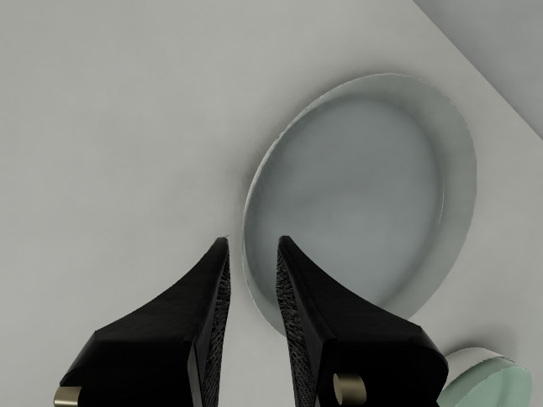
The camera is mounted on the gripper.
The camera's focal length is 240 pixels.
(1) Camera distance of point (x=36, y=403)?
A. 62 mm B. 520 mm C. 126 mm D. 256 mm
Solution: C
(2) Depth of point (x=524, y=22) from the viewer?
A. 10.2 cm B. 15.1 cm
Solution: B
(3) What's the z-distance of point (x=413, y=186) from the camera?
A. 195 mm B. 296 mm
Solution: A
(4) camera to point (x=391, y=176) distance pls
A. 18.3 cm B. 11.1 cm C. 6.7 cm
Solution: A
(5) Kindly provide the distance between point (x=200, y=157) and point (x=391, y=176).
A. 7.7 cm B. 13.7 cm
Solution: B
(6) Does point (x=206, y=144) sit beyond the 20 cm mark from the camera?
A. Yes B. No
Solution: B
